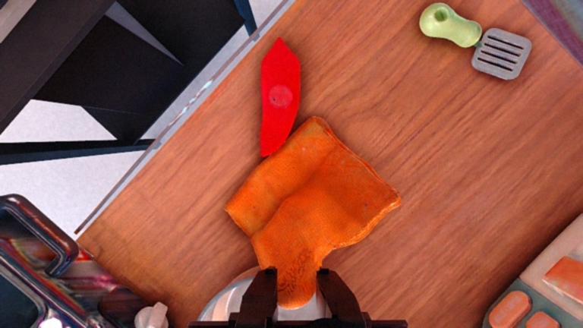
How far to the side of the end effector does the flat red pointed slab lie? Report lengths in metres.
Left: 0.009 m
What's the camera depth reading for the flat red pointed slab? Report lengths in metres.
About 0.224 m
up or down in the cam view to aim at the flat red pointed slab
Up
